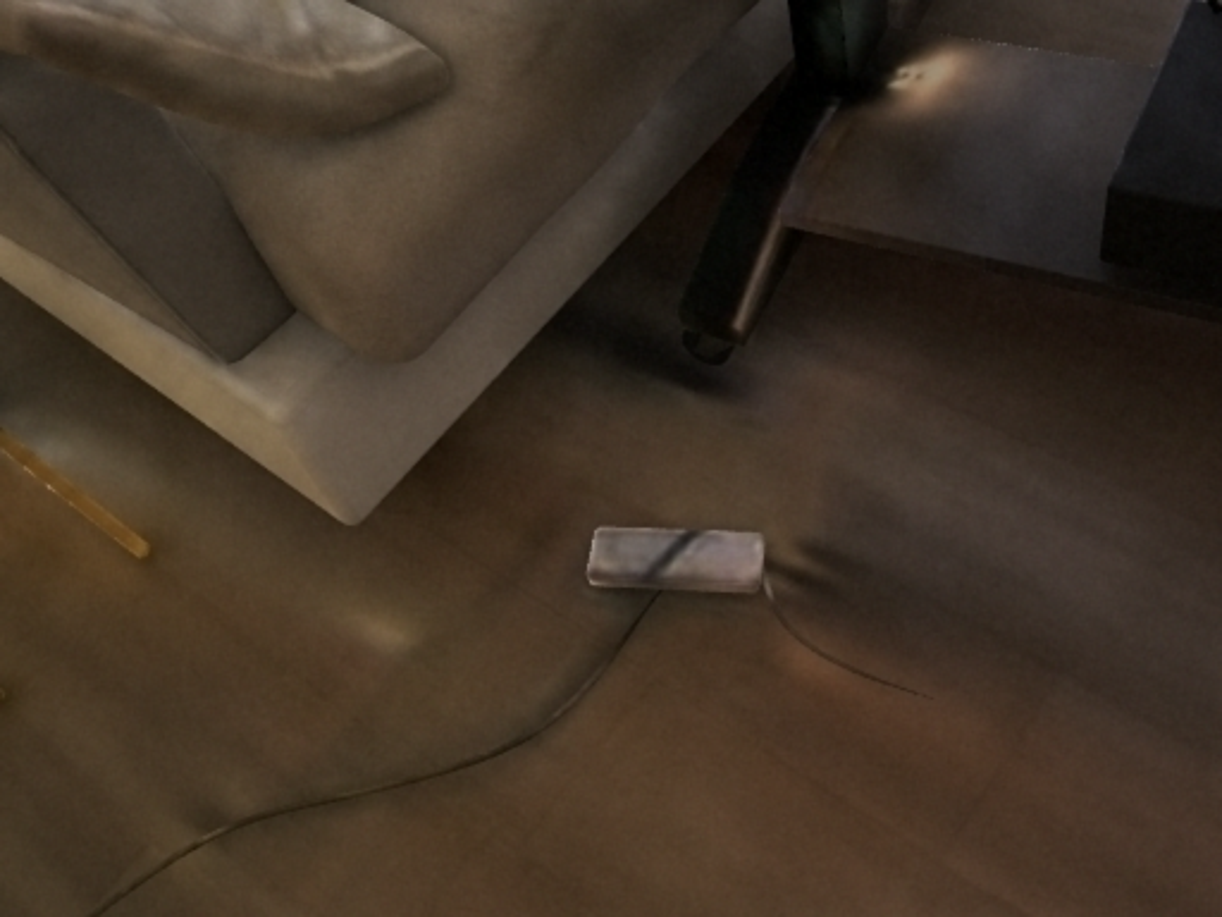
width of the power adapter at (631, 545) in scene: 0.06 m.
the power adapter at (631, 545) max extent: 0.16 m.
the power adapter at (631, 545) camera depth: 1.25 m.
